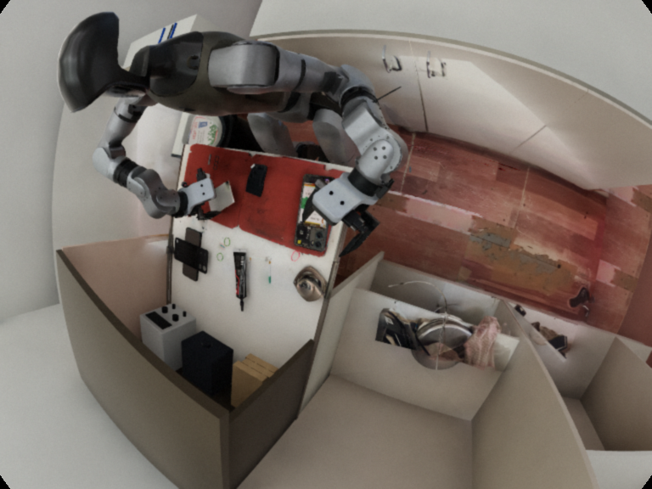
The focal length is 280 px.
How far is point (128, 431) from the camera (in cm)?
43.6
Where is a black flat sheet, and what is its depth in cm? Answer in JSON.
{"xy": [255, 186], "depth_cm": 65.2}
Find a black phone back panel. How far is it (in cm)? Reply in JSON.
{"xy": [184, 253], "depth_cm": 78.2}
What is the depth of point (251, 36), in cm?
55.0
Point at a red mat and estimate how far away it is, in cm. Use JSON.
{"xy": [277, 223], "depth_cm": 64.5}
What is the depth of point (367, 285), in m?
1.130
